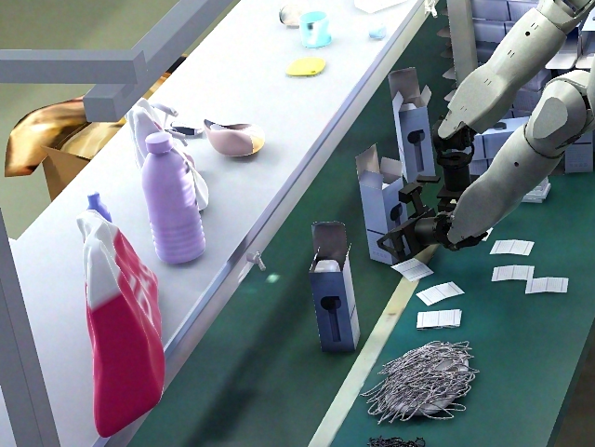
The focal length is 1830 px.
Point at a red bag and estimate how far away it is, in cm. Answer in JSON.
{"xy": [138, 346], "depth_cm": 258.8}
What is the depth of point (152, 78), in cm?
214.4
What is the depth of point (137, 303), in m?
2.65
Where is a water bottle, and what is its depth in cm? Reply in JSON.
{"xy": [160, 164], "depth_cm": 293.8}
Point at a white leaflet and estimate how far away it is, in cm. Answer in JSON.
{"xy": [518, 250], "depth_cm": 389.1}
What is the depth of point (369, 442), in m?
3.34
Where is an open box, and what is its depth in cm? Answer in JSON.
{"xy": [406, 82], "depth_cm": 421.4}
